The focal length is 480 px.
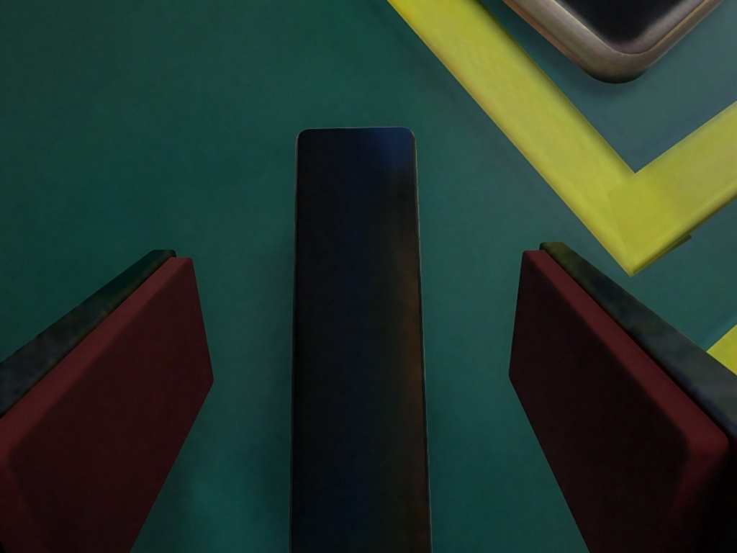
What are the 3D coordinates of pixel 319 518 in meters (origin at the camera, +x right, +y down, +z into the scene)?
(-0.008, 0.040, 0.078)

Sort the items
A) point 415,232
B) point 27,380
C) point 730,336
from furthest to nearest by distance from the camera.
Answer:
point 730,336, point 415,232, point 27,380

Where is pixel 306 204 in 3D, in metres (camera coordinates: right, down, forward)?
(-0.012, -0.014, 0.089)

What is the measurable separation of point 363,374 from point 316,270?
20mm

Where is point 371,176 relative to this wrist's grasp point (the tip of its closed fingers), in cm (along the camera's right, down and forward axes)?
(0.2, -2.6, 1.3)

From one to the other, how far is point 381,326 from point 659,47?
0.382 feet

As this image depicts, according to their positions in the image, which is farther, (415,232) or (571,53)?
(571,53)

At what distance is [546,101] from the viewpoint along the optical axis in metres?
0.141

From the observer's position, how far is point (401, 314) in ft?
0.277

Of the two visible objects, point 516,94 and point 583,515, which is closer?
point 583,515

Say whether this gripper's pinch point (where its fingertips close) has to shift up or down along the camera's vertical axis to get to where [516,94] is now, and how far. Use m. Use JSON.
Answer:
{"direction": "up", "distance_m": 0.061}

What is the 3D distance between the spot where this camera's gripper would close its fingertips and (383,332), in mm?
8

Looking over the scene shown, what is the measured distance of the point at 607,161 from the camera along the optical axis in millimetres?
136

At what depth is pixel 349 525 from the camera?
0.077m

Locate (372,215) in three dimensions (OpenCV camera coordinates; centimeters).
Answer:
(0.1, -1.1, 8.9)

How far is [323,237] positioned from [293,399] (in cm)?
3.0

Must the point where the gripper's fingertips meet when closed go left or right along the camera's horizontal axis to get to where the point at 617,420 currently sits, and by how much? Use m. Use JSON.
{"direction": "right", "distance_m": 0.025}

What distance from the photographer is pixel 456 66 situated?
14.3 centimetres

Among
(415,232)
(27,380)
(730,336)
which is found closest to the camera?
(27,380)

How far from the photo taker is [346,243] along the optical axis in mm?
87

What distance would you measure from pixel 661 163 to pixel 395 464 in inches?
4.57

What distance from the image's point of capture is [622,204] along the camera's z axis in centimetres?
13.3

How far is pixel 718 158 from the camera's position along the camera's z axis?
0.446ft

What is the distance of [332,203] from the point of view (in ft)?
0.292

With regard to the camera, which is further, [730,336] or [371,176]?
[730,336]

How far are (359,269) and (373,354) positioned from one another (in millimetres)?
15

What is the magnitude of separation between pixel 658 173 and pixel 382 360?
10.5 centimetres
